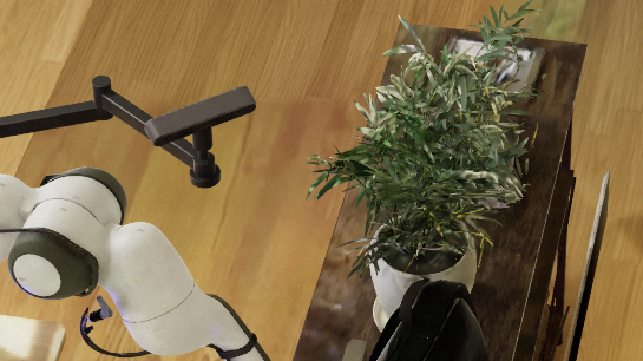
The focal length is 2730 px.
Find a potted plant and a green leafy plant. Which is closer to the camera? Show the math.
Potted plant: at (500, 41), depth ≈ 473.8 cm
Green leafy plant: at (448, 178), depth ≈ 424.4 cm
Depths: 424.4 < 473.8
Answer: green leafy plant
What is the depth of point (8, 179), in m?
3.683
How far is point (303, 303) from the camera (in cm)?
564.4
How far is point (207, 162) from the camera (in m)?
4.169
